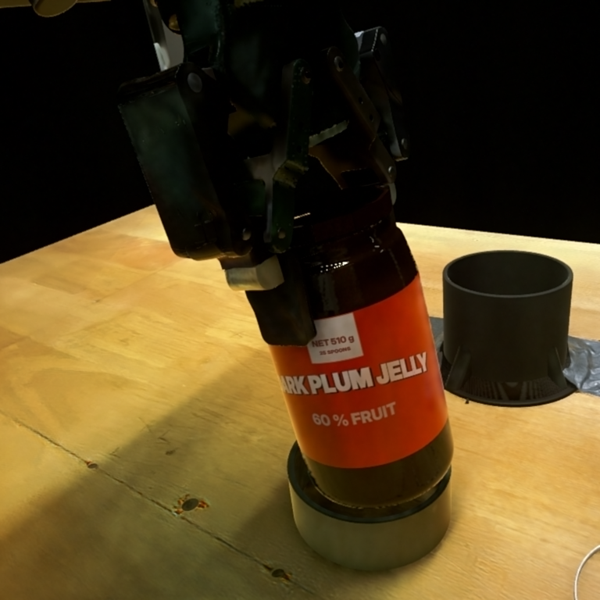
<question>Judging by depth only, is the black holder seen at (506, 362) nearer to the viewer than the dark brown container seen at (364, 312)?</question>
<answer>no</answer>
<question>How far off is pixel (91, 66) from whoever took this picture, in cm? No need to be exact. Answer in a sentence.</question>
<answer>I'd estimate 86 cm.</answer>
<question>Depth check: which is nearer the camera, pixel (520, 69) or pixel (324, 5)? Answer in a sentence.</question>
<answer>The closer one is pixel (324, 5).</answer>
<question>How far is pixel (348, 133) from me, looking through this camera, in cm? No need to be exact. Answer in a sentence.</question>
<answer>I'd say 25 cm.</answer>
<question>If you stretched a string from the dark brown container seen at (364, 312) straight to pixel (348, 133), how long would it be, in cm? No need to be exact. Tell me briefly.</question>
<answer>Looks like 8 cm.</answer>
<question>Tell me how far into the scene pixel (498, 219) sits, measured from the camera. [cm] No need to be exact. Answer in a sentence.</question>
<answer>Its depth is about 87 cm.</answer>
